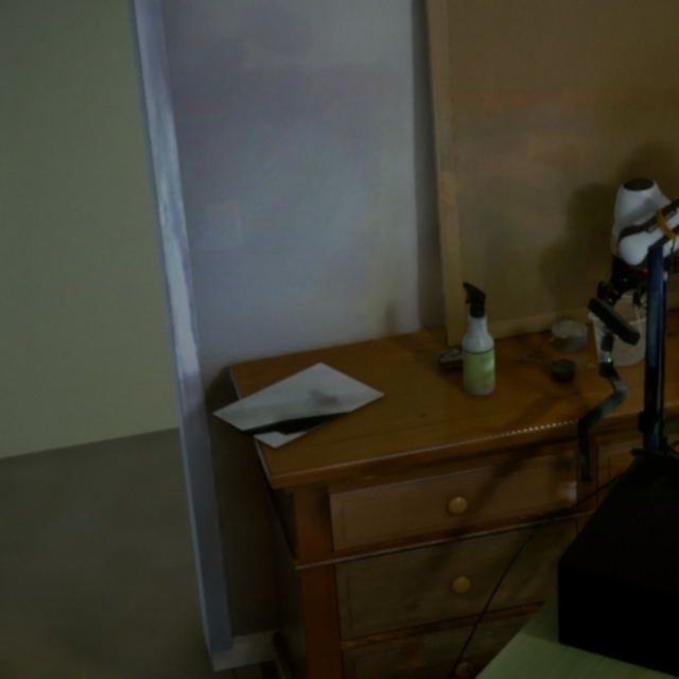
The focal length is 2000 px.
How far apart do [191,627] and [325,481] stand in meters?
1.095

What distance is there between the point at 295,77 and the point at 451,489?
96.8 cm

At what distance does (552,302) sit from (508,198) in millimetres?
293

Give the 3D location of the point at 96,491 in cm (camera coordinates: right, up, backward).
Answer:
(-71.0, -44.4, -584.2)

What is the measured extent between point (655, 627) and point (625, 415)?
76.2 cm

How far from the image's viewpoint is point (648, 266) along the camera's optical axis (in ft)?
12.878

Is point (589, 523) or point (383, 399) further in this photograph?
point (383, 399)

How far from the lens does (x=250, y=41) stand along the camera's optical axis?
14.182 ft

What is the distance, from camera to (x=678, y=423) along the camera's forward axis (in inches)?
176.58

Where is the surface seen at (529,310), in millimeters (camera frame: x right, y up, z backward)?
(444, 68, -4673)

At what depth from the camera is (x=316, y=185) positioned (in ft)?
14.833

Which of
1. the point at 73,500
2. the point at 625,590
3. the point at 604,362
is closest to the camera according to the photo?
the point at 625,590

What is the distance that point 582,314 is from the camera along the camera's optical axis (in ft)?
15.449

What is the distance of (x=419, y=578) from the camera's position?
4.522m

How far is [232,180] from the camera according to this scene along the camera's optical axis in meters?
4.469

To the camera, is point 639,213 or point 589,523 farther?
point 639,213

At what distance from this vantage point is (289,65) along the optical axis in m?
4.368
